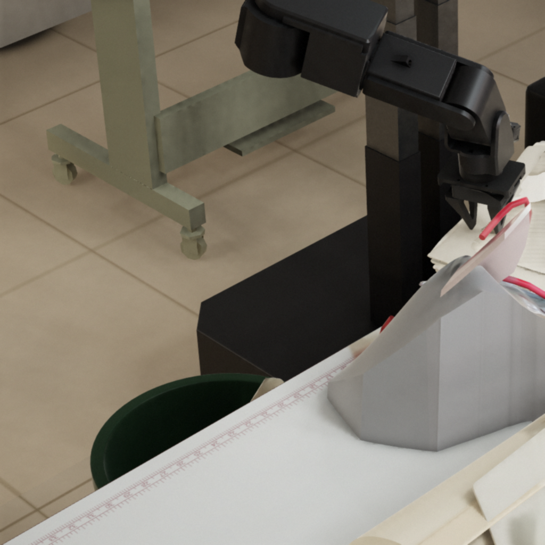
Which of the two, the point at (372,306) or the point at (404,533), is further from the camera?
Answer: I think the point at (372,306).
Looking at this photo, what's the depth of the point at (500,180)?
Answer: Its depth is about 2.54 meters.
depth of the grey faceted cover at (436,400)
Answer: Somewhere near 2.25 meters.
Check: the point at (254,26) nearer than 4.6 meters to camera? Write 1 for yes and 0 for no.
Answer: 1
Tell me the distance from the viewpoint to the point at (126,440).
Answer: The depth is 2.70 meters.
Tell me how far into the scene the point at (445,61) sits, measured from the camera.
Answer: That's 2.46 meters.
